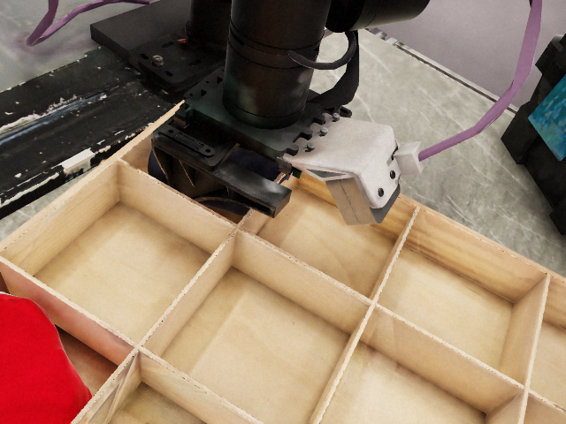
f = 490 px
**Which one is farther, camera-wise: the point at 536,322 or the point at 84,404? Use a full sentence.**
Ranking the point at 536,322 and the point at 84,404 by depth, the farther comes out as the point at 536,322.

**Checking: how far is the point at 291,28 from my camera right now? [cm] A rough figure will do. Use a full sentence.**
Along the camera's viewing axis, the point at 291,28 is 27 cm out.

**need distance the point at 346,339 to the point at 536,322
[cm] A rough figure will do. Use a full sentence.**
The Euclidean distance from the point at 346,339 to the point at 536,322 measures 14 cm.

